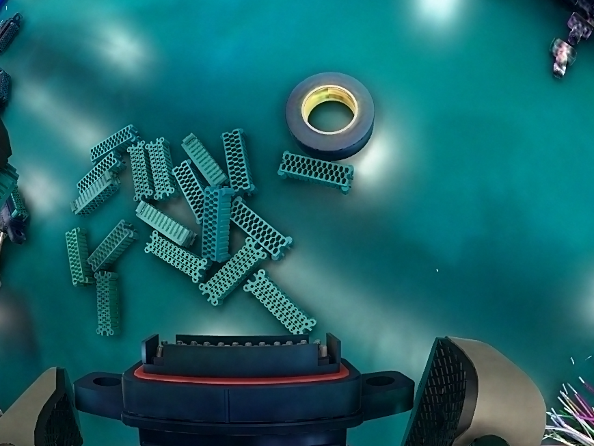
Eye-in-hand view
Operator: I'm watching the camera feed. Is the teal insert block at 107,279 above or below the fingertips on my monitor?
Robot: above
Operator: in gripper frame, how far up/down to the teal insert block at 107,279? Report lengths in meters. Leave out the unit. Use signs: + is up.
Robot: -0.033
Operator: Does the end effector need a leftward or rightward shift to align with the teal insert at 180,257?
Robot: left
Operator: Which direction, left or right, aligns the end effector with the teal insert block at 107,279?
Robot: left
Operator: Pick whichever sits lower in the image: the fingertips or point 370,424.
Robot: point 370,424
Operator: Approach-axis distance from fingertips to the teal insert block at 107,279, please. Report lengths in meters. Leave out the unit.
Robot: 0.149
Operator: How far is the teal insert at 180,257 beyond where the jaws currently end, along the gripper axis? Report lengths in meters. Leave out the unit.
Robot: 0.141
